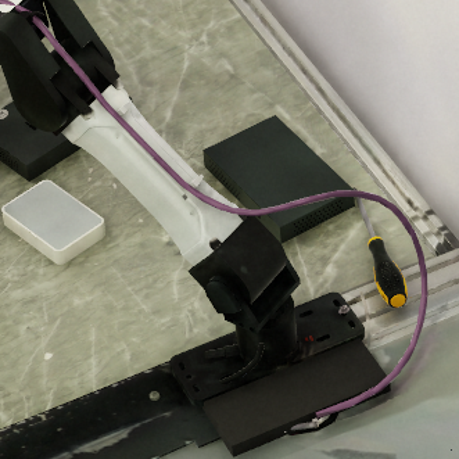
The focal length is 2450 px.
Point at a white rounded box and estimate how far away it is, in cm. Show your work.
Position in the image: (63, 217)
Opposite edges: (34, 247), (72, 196)
Size in pixels = √((72 - 34)² + (247 - 196)²) = 64 px
True size ≈ 7.4 cm
Distance = focal length · true size / size in pixels = 2450 · 7.4 / 64 = 283.3 cm
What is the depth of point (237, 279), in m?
2.46
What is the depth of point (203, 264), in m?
2.48
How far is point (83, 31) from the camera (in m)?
2.47
